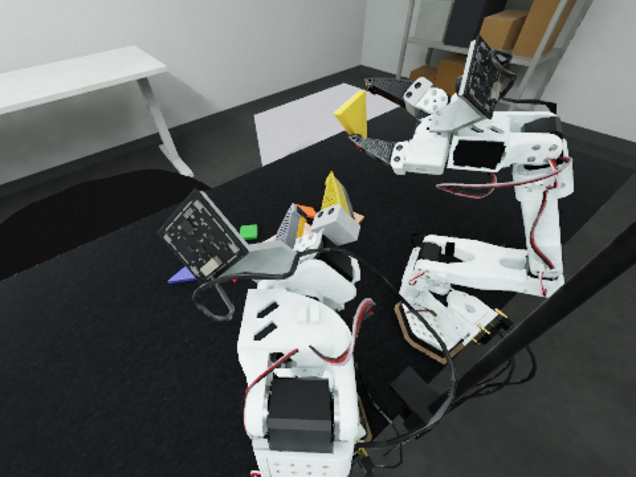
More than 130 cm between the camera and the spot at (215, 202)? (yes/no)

No

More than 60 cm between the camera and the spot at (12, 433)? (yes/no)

No

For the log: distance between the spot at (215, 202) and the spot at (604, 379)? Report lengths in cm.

149.1

